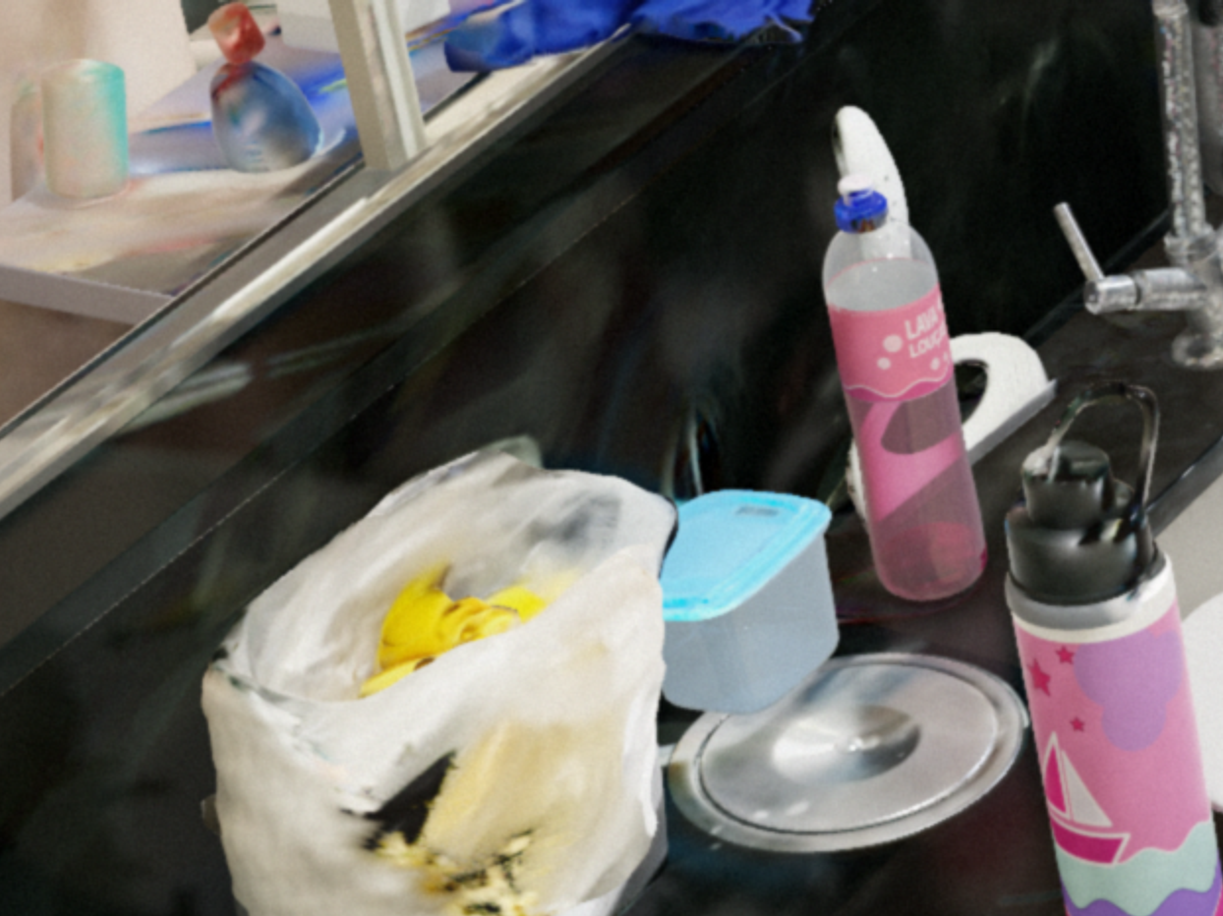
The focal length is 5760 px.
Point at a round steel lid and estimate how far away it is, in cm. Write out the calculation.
Location: (840, 744)
Edge pixels: (702, 777), (994, 718)
Apparent span = √((994 − 702)² + (777 − 718)²) = 298 px
Actual span ≈ 14.3 cm
Distance from the camera = focal length × actual span / apparent span = 5760 × 14.3 / 298 = 276.4 cm
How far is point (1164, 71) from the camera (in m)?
2.95
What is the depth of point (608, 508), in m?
2.74
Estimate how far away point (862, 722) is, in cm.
278.5
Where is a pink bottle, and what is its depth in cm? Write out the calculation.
Location: (881, 344)
Edge pixels: (843, 396), (955, 375)
Apparent span = √((955 − 843)² + (396 − 375)²) = 114 px
Actual span ≈ 5.6 cm
Distance from the camera = focal length × actual span / apparent span = 5760 × 5.6 / 114 = 282.9 cm
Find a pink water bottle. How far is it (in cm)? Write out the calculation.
Location: (1147, 744)
Edge pixels: (1024, 682), (1187, 659)
Apparent span = √((1187 − 1024)² + (682 − 659)²) = 165 px
Actual span ≈ 7.1 cm
Distance from the camera = focal length × actual span / apparent span = 5760 × 7.1 / 165 = 247.9 cm
